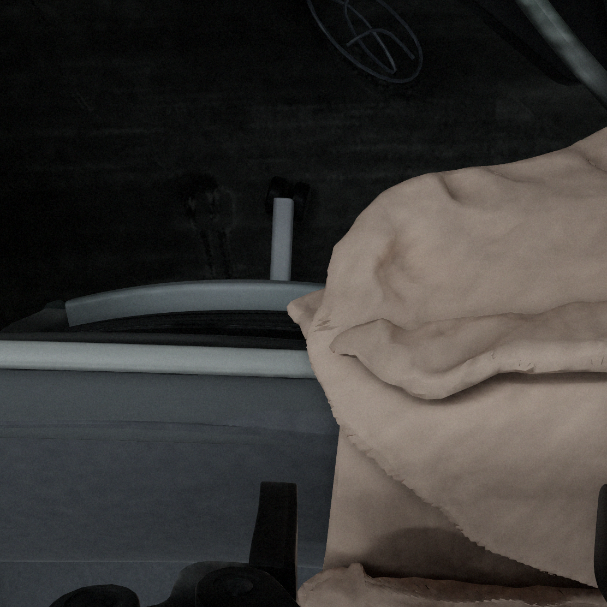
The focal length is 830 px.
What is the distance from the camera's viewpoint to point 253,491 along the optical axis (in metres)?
0.255

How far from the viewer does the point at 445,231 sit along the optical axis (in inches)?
7.57

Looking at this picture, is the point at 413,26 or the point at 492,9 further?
the point at 413,26

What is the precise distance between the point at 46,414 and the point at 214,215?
1.052m

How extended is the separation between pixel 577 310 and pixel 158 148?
1.136m

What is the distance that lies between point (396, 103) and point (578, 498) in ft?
3.647

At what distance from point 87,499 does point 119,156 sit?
105.3 cm

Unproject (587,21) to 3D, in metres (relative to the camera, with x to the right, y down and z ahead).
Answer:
(0.151, -0.150, 0.448)

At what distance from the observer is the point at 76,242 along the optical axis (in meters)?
1.273

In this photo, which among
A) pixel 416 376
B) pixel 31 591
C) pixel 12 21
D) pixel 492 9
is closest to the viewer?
pixel 416 376

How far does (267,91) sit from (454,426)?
1.111m

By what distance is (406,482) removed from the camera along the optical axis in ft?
0.611

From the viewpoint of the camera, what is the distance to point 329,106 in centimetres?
123.9

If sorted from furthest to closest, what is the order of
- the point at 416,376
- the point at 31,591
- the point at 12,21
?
the point at 12,21 > the point at 31,591 > the point at 416,376

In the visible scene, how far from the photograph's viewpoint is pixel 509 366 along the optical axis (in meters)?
0.162

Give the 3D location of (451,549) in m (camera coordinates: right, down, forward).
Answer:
(0.037, 0.062, 0.209)

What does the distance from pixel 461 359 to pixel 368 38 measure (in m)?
1.124

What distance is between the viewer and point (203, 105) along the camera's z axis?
4.061 ft

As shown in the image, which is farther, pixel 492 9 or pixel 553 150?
pixel 553 150

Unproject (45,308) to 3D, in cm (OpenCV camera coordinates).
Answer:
(-23.9, 0.4, 76.7)

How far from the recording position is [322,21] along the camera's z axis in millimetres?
1217

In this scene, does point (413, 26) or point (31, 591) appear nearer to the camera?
point (31, 591)

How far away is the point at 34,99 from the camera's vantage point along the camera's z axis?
1.235m
